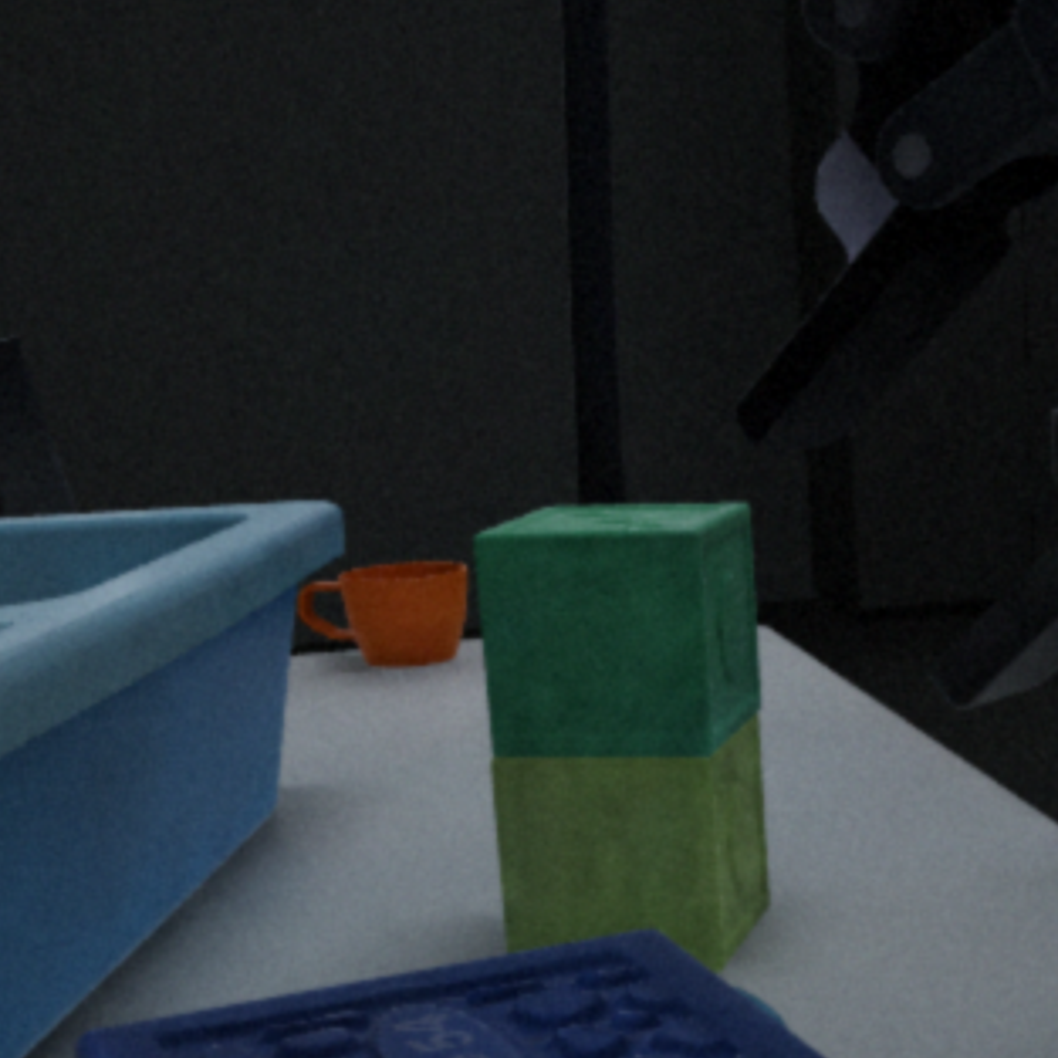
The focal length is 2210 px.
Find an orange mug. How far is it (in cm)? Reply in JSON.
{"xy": [393, 633], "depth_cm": 94.5}
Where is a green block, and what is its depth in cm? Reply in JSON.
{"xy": [647, 620], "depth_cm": 51.5}
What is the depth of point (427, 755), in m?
0.783
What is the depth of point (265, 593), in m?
0.604
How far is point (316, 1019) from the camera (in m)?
0.188
